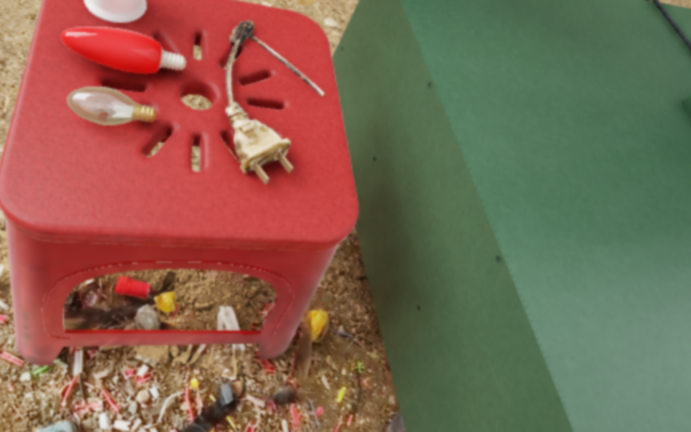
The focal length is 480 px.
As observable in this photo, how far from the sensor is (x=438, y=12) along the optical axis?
0.45m

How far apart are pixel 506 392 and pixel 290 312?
0.530 ft

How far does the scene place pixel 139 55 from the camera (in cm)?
26.8

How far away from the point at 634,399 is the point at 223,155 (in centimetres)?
29.1

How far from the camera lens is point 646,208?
1.383ft

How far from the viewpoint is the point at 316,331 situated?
524 mm

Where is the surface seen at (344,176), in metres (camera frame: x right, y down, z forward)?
(-0.004, -0.027, 0.309)

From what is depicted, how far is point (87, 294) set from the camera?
450mm

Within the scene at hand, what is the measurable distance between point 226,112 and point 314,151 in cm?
6.1

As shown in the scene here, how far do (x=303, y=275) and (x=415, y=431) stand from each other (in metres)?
0.20

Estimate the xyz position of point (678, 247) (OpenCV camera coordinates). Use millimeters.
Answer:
(256, 22, 412)

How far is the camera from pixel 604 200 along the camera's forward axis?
0.41 metres

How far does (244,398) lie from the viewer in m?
0.46

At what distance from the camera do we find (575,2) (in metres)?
0.57
